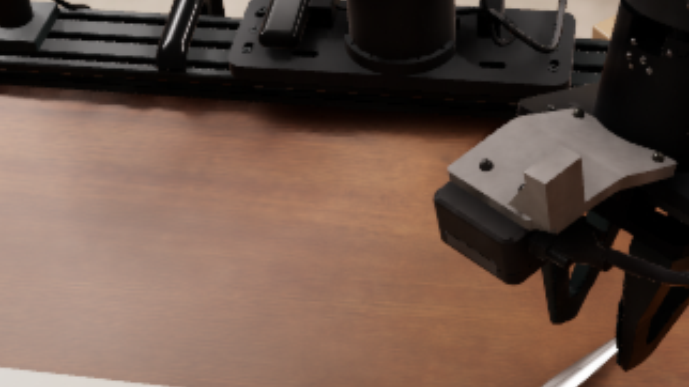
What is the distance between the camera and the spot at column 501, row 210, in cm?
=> 51.4cm
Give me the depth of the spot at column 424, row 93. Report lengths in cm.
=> 81.1cm
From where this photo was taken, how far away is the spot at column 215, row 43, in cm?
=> 86.0cm
